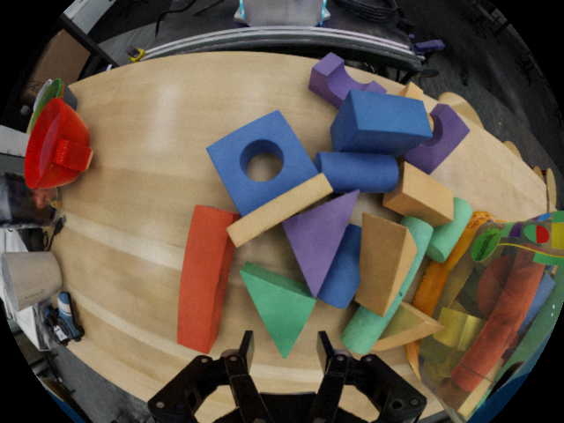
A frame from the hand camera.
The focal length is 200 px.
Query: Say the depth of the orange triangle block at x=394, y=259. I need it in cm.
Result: ~13.1 centimetres.
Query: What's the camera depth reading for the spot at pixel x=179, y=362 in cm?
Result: ~20.1 centimetres.
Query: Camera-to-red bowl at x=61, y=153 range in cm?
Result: ~13.5 centimetres.
